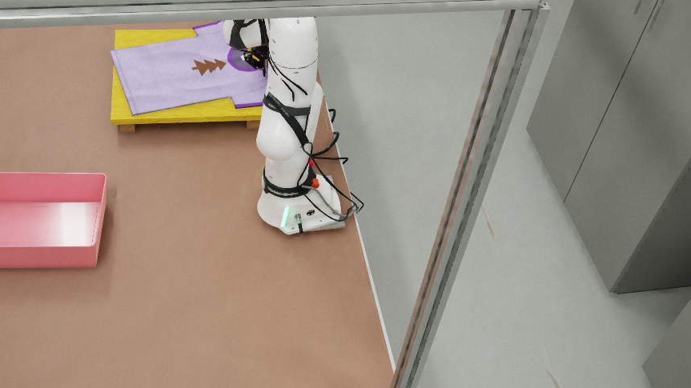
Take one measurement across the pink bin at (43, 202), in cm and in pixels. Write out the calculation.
Physical span ≈ 25.5 cm
Opposite edges: (30, 172), (30, 268)
Span in the image = 268 − 172 = 96 px
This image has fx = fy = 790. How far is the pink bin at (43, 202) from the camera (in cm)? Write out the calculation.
Distance = focal length × physical span / span in the image = 790 × 25.5 / 96 = 209.8 cm
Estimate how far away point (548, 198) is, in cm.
333.0
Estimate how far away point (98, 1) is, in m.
0.824
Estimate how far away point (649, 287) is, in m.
2.980
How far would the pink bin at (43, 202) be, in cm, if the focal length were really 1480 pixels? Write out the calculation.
Distance = focal length × physical span / span in the image = 1480 × 25.5 / 96 = 393.1 cm
